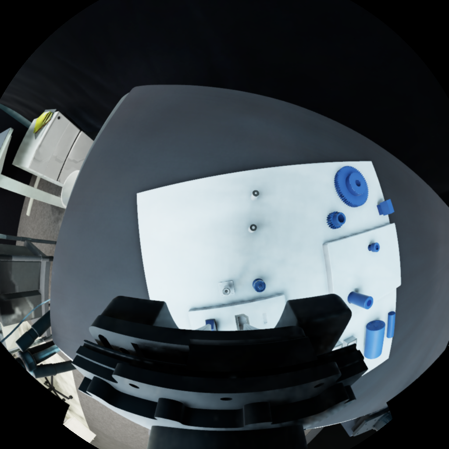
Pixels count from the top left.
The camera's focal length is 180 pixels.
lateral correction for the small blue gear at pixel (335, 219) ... Right
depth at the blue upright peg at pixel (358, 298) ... 6.3in
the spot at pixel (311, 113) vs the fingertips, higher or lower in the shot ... Higher
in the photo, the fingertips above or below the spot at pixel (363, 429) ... Above
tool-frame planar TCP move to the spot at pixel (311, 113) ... 5.8in right and 9.7in up
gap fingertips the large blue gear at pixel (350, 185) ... 9.0in
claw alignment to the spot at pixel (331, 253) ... 5.1in right and 1.6in up
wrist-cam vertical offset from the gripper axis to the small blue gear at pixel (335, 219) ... 3.2in up
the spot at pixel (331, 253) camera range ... 7.4in
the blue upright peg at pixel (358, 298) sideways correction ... 6.3in right
